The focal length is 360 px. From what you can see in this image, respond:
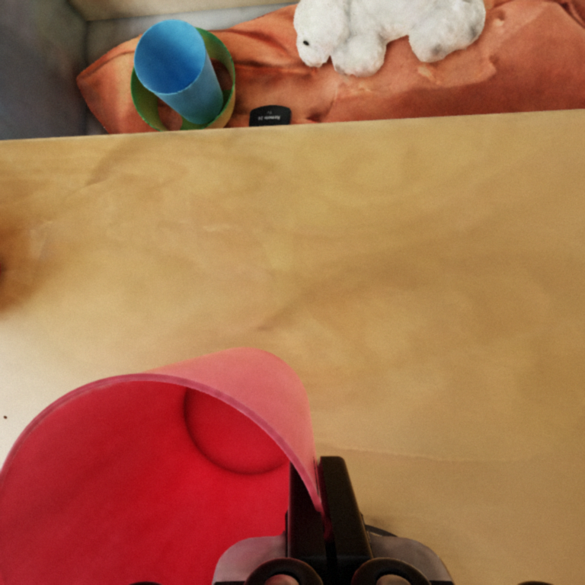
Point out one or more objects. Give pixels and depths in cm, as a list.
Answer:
- blue cup [180, 59]: 40.9 cm

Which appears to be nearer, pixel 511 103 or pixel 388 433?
pixel 388 433

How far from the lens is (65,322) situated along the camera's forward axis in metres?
0.25

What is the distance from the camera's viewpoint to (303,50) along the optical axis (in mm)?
393

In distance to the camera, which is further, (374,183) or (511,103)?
(511,103)

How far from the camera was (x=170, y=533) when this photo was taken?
0.12 metres

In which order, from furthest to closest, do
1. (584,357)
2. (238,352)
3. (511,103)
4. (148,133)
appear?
(511,103)
(148,133)
(584,357)
(238,352)

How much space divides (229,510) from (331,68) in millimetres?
446

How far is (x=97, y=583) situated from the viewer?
9.8 centimetres

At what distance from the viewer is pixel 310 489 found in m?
0.07

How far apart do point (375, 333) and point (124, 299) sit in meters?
0.17

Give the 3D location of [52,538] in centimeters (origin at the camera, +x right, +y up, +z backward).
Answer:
(-6.2, -6.3, -9.4)

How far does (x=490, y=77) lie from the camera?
0.37 meters

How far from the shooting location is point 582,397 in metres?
0.21

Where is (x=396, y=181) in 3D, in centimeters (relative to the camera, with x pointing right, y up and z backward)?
(6.3, 6.7, -22.1)

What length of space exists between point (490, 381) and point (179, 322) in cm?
19.7

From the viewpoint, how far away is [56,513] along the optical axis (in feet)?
0.32

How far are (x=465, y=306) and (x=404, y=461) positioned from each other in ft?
0.34
